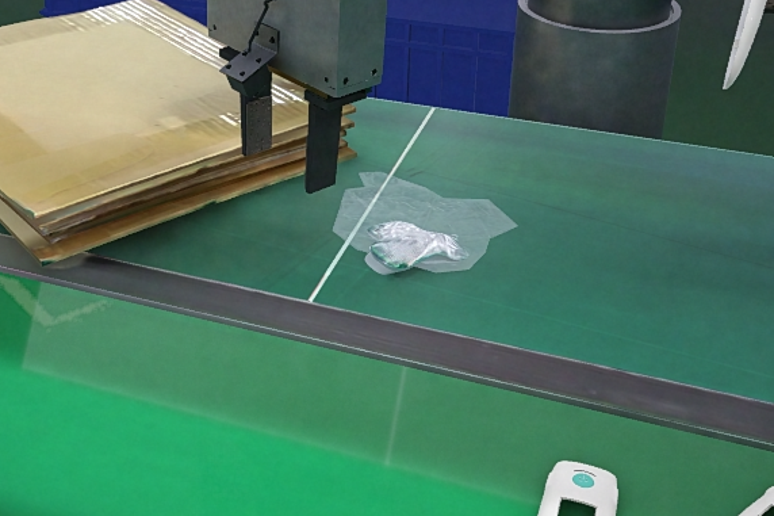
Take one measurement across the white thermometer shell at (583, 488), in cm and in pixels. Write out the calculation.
Actual span ≈ 4.0 cm
Endpoints: (545, 488), (616, 488)
Span in pixels = 616 - 545 = 71 px
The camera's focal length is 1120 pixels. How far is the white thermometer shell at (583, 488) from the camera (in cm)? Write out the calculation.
Depth = focal length × actual span / span in pixels = 1120 × 4.0 / 71 = 63.1 cm
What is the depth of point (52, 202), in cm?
84.8
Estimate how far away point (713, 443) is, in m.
0.676
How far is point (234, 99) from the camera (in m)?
1.010
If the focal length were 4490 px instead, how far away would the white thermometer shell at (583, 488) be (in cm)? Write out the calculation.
Depth = focal length × actual span / span in pixels = 4490 × 4.0 / 71 = 253.0 cm
